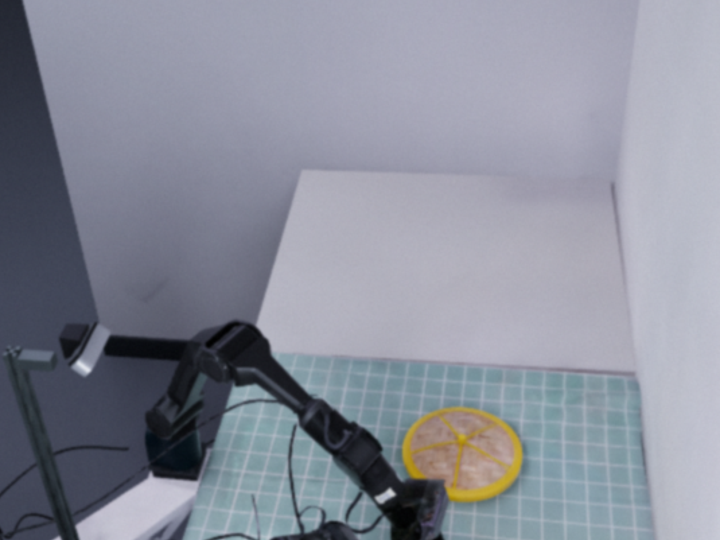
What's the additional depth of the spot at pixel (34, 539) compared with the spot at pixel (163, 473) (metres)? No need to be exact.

0.8 meters

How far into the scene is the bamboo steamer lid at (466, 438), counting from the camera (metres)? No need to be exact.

1.9 meters

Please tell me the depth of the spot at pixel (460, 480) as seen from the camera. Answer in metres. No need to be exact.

1.9 meters

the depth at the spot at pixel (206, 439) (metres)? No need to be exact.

3.0 meters

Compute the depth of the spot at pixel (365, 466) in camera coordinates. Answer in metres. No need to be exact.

1.6 meters

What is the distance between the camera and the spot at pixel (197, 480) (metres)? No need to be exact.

1.9 meters

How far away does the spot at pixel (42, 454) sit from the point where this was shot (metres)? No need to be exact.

1.5 meters

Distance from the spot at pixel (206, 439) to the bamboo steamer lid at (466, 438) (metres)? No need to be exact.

1.3 meters

